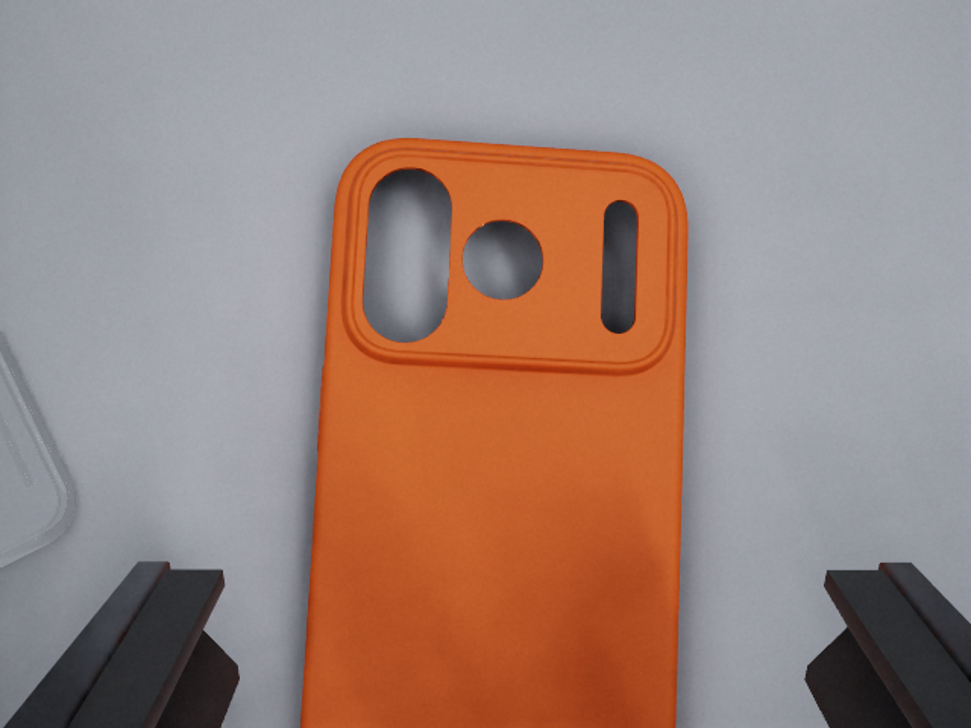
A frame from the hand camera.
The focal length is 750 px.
- closer_to_gripper the orange phone case at pixel column 518, row 439 or the spot at column 956, row 272: The orange phone case at pixel column 518, row 439
- in-plane offset from the gripper axis to the spot at column 498, row 213: Left: 0.00 m and up: 0.04 m
- fingertips → the spot at column 507, row 639: 0.04 m
- the spot at column 498, row 213 observed depth: 0.16 m
